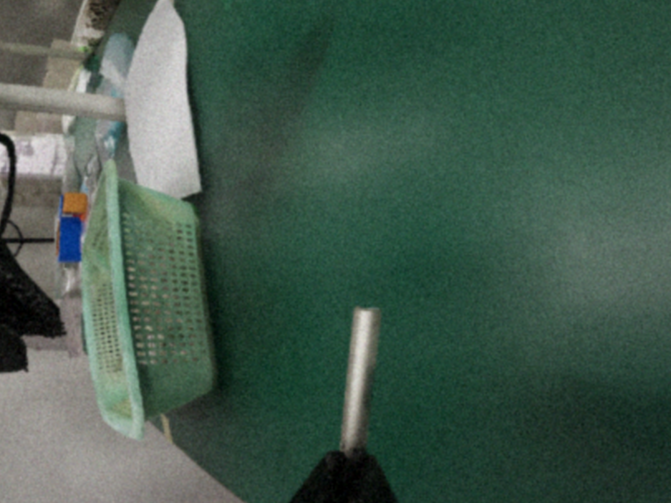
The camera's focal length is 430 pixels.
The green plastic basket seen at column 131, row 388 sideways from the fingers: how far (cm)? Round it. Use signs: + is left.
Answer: 15
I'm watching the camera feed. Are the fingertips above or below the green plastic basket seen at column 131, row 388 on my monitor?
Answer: below
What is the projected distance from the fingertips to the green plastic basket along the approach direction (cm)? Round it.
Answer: 13
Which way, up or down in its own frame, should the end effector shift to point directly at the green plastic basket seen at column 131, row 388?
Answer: down
